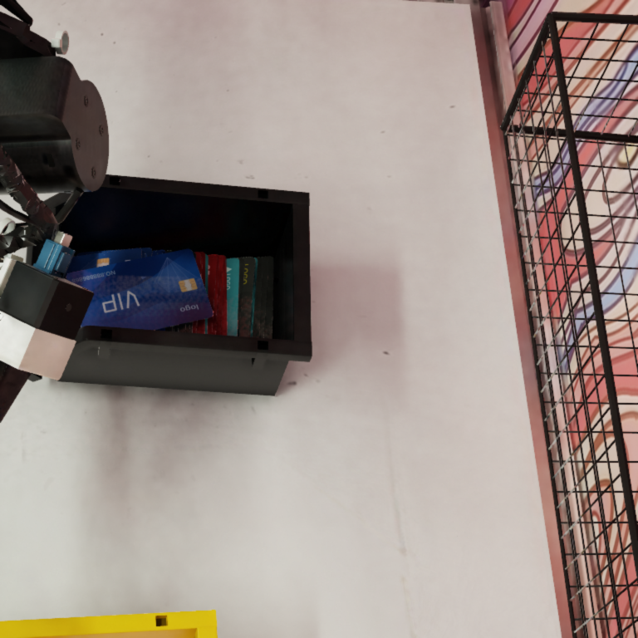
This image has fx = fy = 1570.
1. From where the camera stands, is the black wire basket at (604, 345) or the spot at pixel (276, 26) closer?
black wire basket at (604, 345)
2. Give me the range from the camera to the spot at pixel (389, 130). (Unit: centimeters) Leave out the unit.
115.7
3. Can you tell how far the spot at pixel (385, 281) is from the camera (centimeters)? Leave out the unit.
109.4
